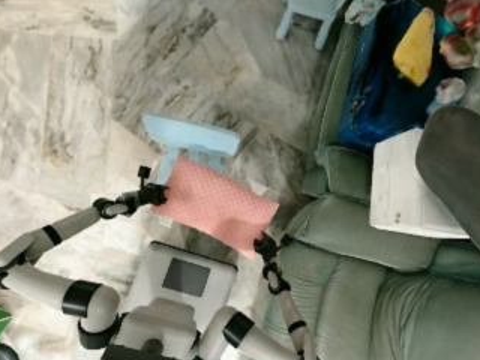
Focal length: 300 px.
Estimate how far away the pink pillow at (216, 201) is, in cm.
116.8
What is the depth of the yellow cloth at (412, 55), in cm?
125.8
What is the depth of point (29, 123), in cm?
160.2
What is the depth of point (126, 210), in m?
0.981
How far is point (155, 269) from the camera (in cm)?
147.7
